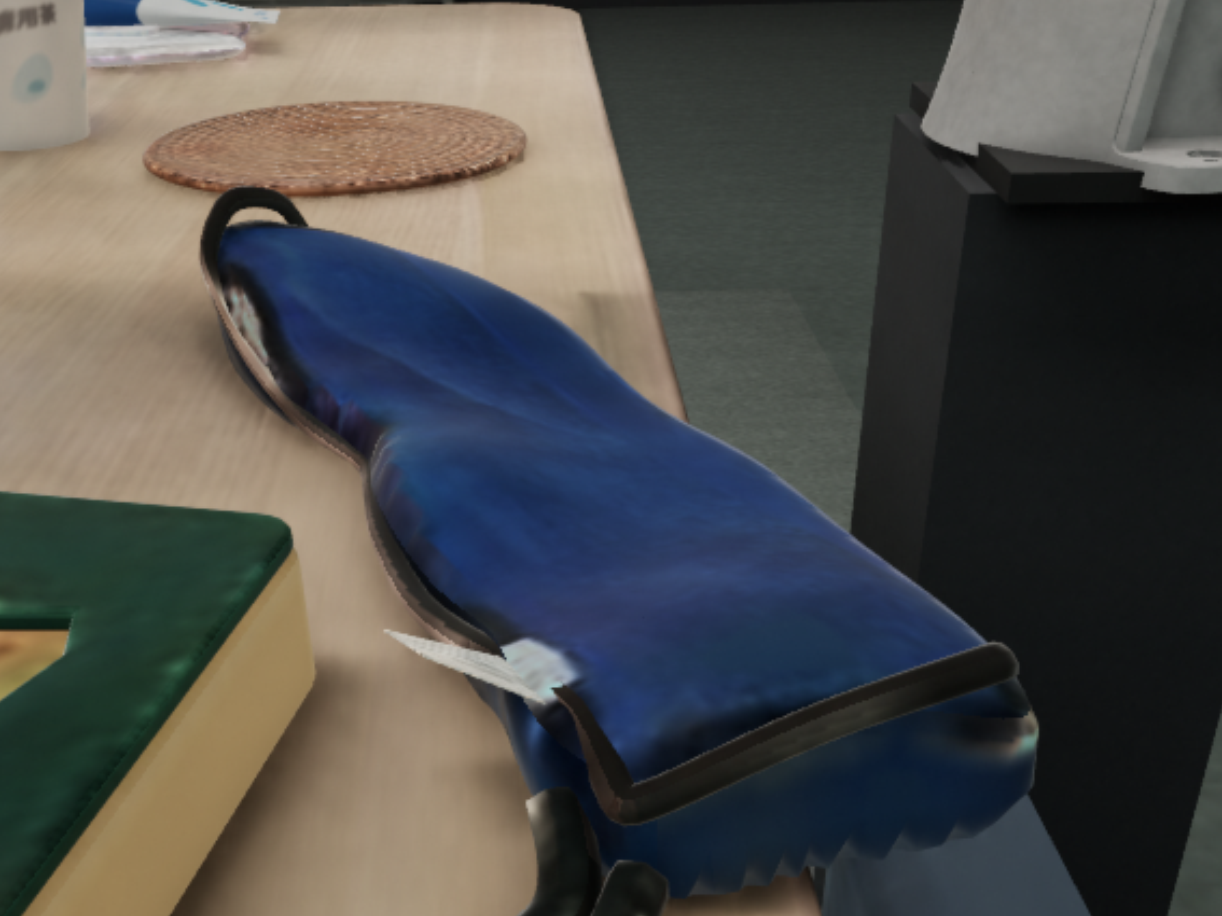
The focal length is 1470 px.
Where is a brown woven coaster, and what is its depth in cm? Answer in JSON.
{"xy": [410, 147], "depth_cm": 59.3}
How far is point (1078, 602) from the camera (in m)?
0.623
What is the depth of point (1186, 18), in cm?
51.0
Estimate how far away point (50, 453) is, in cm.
34.7
